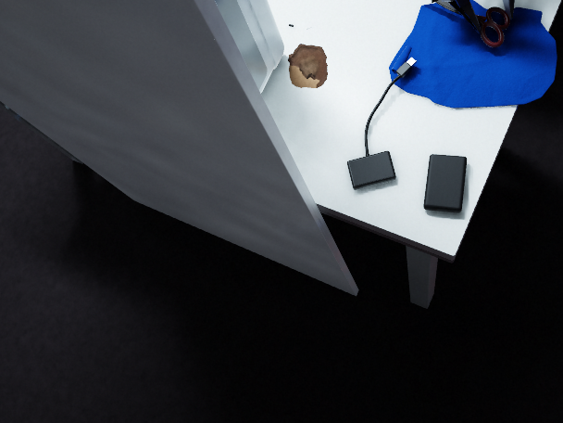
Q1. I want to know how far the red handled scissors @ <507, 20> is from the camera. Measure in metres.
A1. 0.985

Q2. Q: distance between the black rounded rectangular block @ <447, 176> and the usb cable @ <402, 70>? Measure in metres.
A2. 0.204

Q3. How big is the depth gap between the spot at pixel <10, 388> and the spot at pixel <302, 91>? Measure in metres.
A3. 0.759

